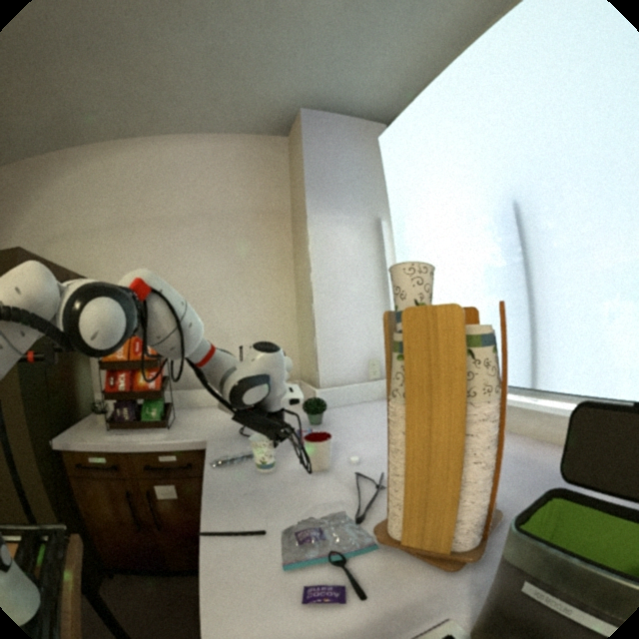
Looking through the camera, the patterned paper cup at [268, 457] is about 0.823 m away.
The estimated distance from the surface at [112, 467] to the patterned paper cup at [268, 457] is 0.771 m.
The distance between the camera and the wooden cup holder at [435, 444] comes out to 0.401 m.
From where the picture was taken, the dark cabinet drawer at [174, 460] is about 1.066 m away.
